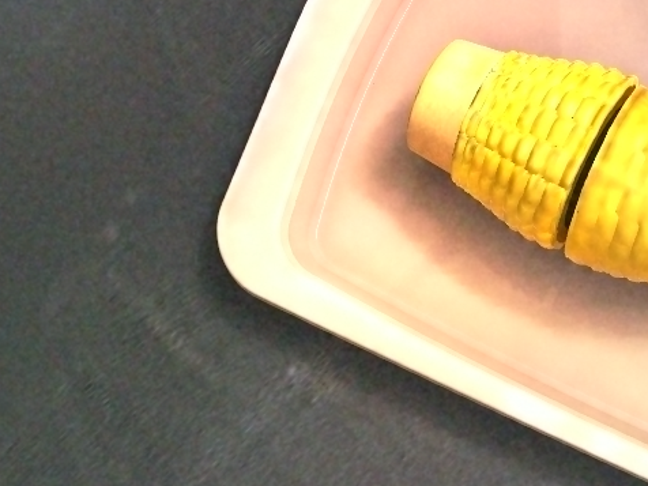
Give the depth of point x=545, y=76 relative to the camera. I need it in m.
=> Around 0.259 metres.
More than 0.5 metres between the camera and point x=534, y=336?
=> Nope.
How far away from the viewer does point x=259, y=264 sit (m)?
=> Around 0.275 metres.
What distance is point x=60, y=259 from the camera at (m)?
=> Around 0.294 metres.
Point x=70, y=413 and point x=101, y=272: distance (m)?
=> Around 0.032 metres.
